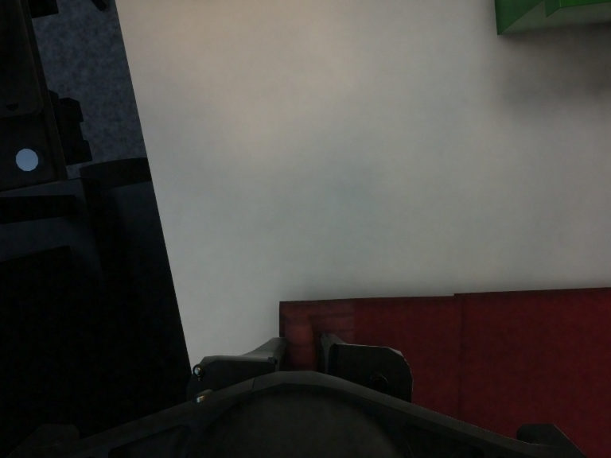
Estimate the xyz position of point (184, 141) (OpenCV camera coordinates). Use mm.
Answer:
(-56, -40, 208)

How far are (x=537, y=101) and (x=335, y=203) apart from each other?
0.104 meters

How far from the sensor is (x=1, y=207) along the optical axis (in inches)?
21.01

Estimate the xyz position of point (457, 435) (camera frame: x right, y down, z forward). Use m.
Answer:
(0.036, 0.049, 0.106)

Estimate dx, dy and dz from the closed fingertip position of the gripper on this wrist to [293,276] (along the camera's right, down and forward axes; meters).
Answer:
(-0.003, -0.035, 0.016)

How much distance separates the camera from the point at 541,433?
120 millimetres

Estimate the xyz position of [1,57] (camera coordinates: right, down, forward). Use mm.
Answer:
(-114, -64, 169)

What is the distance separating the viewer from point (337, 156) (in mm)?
209

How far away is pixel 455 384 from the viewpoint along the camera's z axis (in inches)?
8.37

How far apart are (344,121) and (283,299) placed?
0.088 metres

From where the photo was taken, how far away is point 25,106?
17.3 centimetres

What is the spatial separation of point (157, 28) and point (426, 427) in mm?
193

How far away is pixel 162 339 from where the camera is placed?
781 mm

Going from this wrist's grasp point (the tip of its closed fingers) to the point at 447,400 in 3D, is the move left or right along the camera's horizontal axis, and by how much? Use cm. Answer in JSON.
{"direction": "right", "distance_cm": 6.9}

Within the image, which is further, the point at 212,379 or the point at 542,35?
the point at 542,35

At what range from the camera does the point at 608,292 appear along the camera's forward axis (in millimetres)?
211

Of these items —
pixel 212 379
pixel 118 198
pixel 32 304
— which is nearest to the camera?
pixel 212 379

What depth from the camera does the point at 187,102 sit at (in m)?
0.207

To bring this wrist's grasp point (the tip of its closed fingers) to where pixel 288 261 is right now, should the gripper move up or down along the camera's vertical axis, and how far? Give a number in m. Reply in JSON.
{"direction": "up", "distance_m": 0.042}

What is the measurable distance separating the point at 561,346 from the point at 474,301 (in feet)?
0.156

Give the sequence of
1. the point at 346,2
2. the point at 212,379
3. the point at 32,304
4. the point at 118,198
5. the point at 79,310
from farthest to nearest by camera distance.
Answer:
the point at 118,198 → the point at 79,310 → the point at 32,304 → the point at 346,2 → the point at 212,379

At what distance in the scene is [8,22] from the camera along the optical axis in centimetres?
17.0

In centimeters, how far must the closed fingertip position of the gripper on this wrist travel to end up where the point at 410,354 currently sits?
5.2

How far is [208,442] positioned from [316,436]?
0.082 ft

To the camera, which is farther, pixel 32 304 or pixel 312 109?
pixel 32 304

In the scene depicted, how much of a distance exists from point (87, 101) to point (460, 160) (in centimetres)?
92.7

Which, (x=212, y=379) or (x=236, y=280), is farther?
(x=236, y=280)
